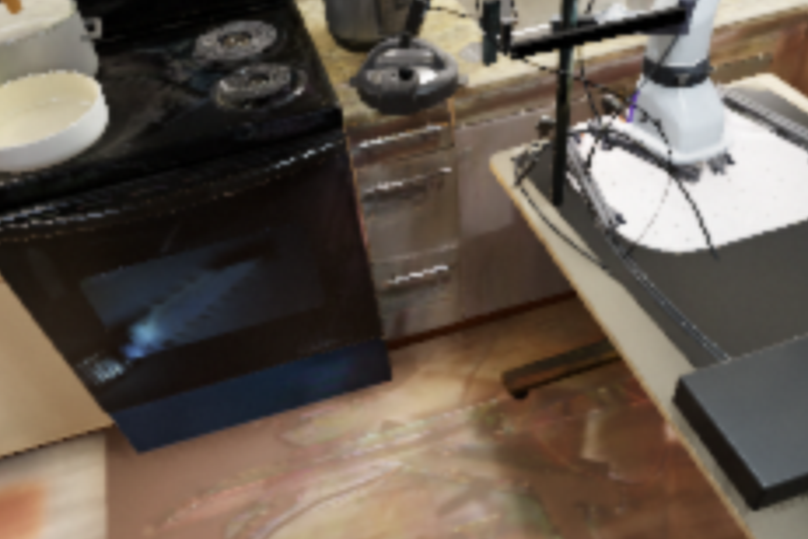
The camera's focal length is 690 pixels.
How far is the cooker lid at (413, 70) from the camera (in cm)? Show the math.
Physical size ≈ 19.0 cm
Edge pixels: (367, 107), (440, 49)
Apparent size = √((440 − 367)² + (107 − 49)²) = 93 px
Depth = focal length × physical size / apparent size = 690 × 19.0 / 93 = 141.0 cm
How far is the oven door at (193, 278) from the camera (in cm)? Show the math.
Physical size ≈ 74.6 cm
Edge pixels: (35, 318), (363, 236)
Apparent size = √((363 − 35)² + (318 − 236)²) = 338 px
Depth = focal length × physical size / apparent size = 690 × 74.6 / 338 = 152.3 cm
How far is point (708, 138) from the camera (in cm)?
130.4
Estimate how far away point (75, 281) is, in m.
1.476
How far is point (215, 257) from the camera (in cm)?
153.2
